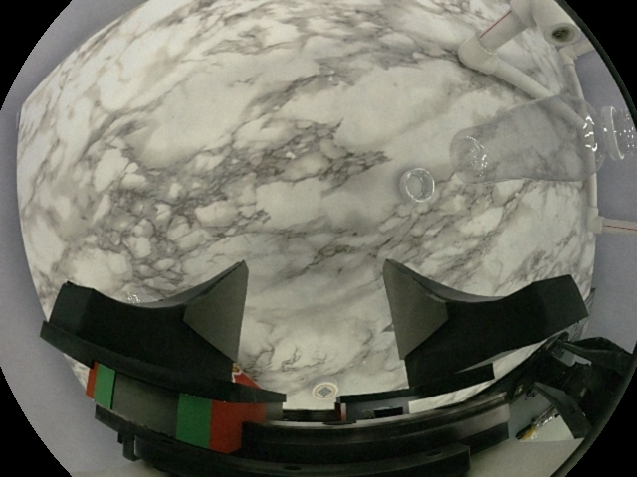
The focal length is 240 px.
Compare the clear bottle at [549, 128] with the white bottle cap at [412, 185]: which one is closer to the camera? Should be the clear bottle.
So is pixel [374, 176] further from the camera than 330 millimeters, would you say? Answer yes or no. No
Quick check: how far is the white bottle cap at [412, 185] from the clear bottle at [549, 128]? They're about 137 millimeters apart.
